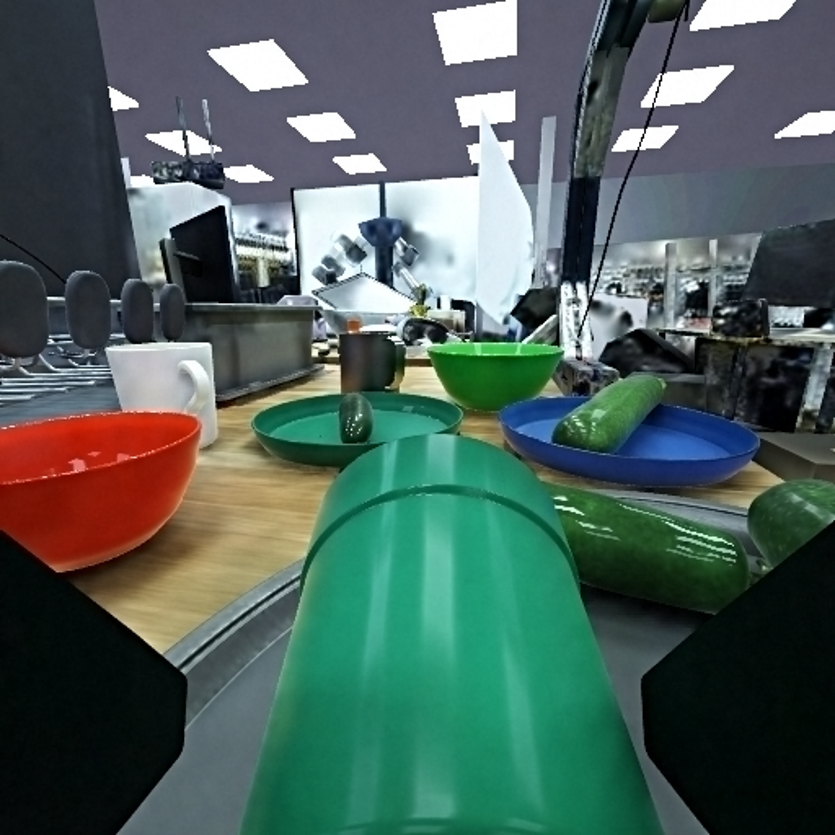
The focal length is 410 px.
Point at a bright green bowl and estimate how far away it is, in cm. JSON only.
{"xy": [462, 377], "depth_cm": 42.6}
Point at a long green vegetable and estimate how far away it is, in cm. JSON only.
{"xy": [596, 419], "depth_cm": 27.4}
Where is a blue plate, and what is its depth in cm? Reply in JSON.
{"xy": [672, 444], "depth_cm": 33.4}
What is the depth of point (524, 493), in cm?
9.7
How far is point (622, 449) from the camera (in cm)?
32.3
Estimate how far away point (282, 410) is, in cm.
40.3
